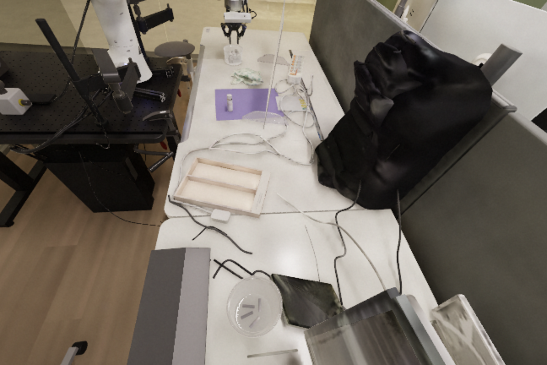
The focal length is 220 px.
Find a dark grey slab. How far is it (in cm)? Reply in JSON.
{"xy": [172, 273], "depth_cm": 54.2}
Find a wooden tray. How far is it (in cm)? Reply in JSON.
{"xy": [213, 193], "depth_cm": 75.6}
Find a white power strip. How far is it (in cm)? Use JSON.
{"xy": [295, 66], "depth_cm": 129.1}
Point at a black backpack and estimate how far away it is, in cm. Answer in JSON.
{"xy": [402, 89], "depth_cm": 51.1}
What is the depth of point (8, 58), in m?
1.109
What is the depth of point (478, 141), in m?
0.539
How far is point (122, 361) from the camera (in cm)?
101.8
